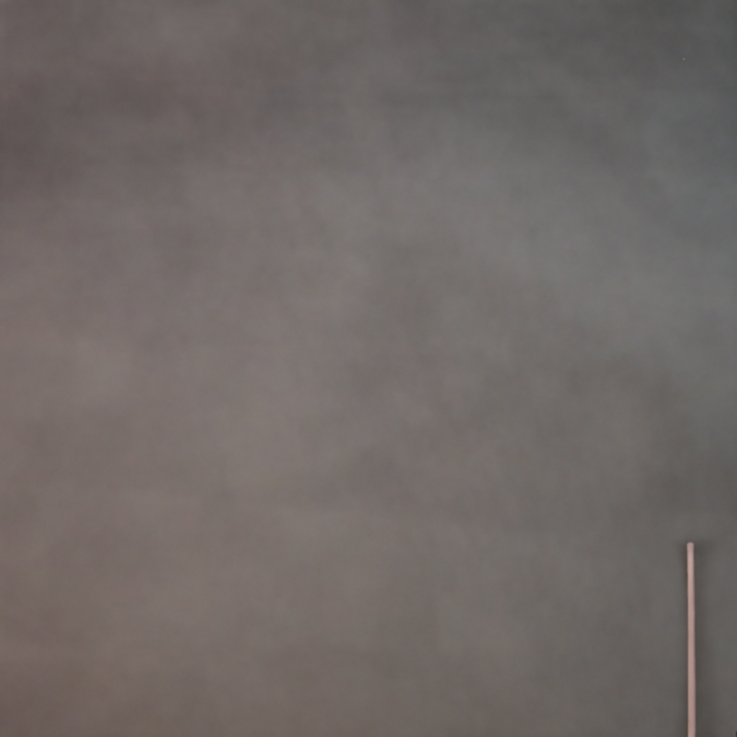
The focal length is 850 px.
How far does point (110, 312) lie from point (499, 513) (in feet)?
1.07

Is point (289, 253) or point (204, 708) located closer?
point (204, 708)

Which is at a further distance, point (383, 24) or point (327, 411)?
point (383, 24)

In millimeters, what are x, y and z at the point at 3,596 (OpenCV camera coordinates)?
(-225, 140, 526)

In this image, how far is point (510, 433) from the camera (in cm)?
62.9

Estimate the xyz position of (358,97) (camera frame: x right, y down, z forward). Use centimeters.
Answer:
(-1.0, -26.0, 82.0)

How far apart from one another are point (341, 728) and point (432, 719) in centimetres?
5.5

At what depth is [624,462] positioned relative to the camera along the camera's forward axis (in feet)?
2.05

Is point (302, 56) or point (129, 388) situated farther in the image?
point (302, 56)

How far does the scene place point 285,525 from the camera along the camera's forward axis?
0.57 meters

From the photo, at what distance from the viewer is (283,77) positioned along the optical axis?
82.4 centimetres

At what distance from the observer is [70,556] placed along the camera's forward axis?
54.5cm

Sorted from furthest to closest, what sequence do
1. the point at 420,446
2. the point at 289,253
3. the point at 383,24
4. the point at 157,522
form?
the point at 383,24, the point at 289,253, the point at 420,446, the point at 157,522

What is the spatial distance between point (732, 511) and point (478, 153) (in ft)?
1.27

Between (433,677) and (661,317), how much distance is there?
35.7 cm

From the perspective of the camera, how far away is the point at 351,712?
51.0 cm

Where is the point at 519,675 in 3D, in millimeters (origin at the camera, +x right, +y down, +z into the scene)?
(94, 191, 532)

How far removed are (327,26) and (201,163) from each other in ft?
0.78

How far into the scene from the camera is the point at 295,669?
0.52 metres

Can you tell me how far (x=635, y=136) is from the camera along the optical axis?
83.0 cm

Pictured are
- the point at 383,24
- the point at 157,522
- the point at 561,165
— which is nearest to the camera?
the point at 157,522

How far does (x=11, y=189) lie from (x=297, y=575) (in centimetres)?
40.9

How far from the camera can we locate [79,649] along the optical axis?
514 mm
